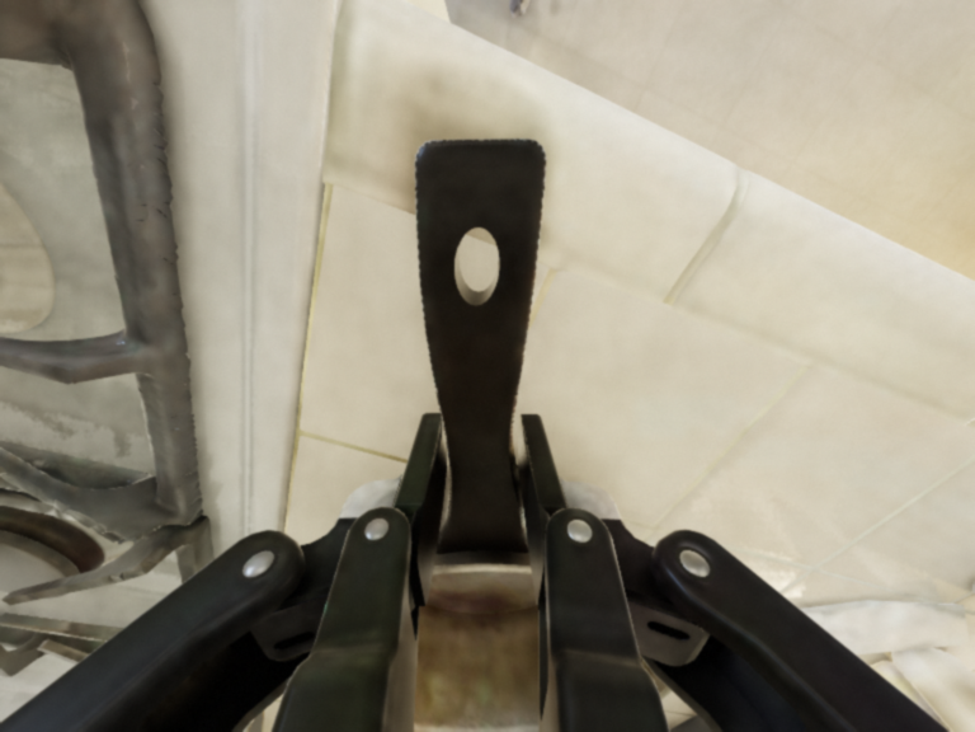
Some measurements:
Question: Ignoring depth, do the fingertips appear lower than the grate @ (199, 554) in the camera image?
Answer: No.

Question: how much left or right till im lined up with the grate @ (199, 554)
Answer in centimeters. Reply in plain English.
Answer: The arm's lateral step to align the jaws with the grate @ (199, 554) is 17.2 cm left.

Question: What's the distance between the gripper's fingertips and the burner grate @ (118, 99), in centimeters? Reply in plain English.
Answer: Measured at the fingertips, my distance to the burner grate @ (118, 99) is 13.8 cm.

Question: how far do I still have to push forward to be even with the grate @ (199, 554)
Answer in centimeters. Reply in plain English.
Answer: Looking down the gripper's axis, the fingertips are behind the grate @ (199, 554) by 4.1 cm.

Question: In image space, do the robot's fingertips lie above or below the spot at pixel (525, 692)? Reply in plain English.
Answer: In the camera image, the robot's fingertips are above the spot at pixel (525, 692).

